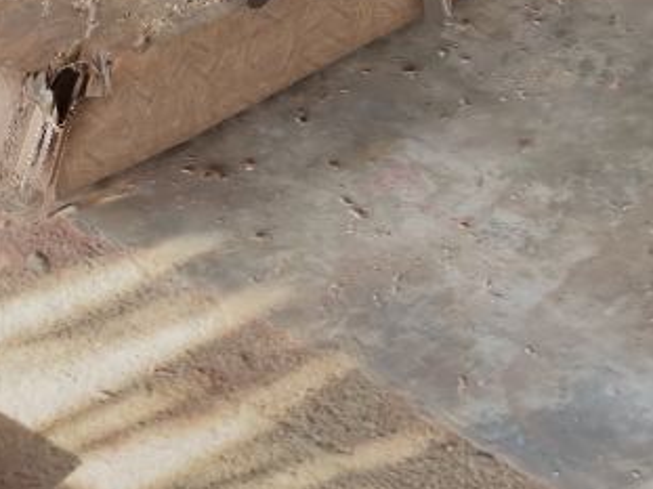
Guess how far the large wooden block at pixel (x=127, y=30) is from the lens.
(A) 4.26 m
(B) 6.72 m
(A)
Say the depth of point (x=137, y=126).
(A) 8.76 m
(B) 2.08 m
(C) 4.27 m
(C)
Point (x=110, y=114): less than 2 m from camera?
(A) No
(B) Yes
(A)
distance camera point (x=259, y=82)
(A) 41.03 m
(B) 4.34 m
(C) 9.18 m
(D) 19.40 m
(B)
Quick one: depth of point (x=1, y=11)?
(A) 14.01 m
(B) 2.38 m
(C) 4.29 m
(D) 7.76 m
(C)
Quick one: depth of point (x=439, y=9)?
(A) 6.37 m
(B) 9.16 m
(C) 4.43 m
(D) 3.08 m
(C)
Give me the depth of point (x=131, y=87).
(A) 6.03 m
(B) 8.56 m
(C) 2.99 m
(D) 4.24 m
(D)
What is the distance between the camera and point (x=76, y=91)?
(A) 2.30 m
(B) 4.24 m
(B)
